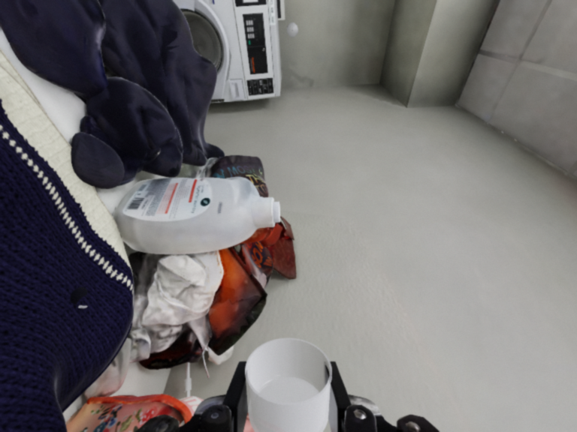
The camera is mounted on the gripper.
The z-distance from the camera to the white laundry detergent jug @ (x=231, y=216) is 41 centimetres.
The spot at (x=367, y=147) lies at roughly 138 centimetres from the camera.
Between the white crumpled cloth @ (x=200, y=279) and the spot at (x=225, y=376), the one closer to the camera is the white crumpled cloth @ (x=200, y=279).
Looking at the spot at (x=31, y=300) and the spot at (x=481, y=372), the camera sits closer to the spot at (x=31, y=300).
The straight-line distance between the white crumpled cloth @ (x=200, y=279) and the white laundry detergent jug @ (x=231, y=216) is 13 centimetres.
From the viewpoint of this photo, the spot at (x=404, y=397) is 52 centimetres away.
